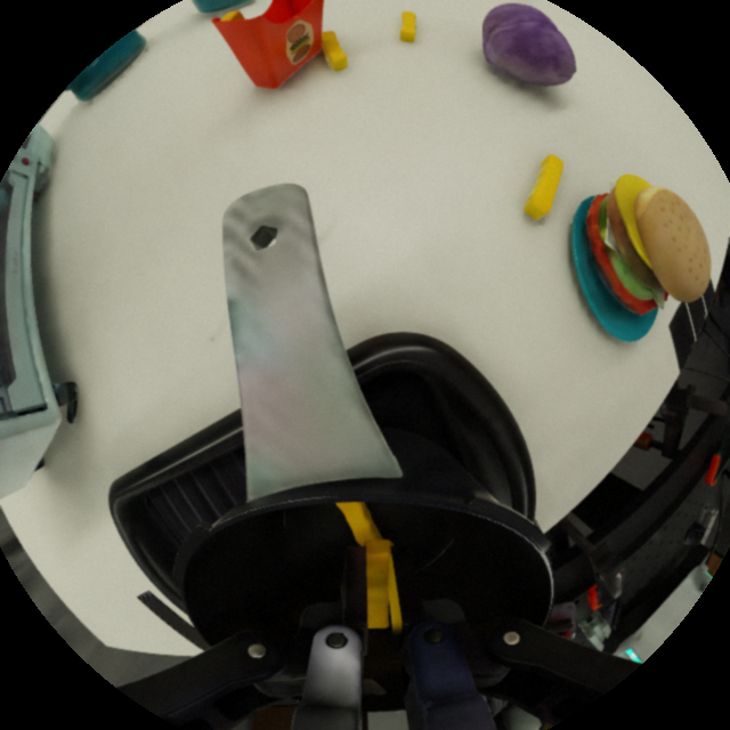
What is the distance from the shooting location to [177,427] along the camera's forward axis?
0.447ft

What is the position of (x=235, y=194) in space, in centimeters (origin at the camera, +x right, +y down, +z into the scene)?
(-7.2, -9.5, 12.5)

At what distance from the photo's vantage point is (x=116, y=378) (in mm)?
134

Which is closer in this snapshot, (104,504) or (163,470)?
(163,470)

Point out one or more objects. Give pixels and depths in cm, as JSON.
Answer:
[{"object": "toy hamburger", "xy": [660, 261], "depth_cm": 7.2}, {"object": "tomato slice", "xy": [619, 288], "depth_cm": 10.5}, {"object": "yellow french fry", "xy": [537, 199], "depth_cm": 11.3}, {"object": "burger patty", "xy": [633, 259], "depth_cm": 8.7}]

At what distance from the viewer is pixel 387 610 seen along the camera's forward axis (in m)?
0.086

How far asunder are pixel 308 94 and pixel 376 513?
255 millimetres

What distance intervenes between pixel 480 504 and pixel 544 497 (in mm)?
142

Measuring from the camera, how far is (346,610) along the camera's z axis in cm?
5.5

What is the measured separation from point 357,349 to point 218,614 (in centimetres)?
11.5

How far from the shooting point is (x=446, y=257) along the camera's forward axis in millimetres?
129

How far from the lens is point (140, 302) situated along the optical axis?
0.427 ft

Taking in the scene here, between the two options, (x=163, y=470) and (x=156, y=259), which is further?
(x=156, y=259)

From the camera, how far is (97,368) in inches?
5.26

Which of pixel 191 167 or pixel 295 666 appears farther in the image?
pixel 191 167

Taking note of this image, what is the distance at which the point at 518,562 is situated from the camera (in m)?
0.069

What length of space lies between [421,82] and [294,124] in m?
0.092

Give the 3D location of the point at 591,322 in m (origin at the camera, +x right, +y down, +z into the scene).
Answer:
(0.138, -0.026, 0.131)
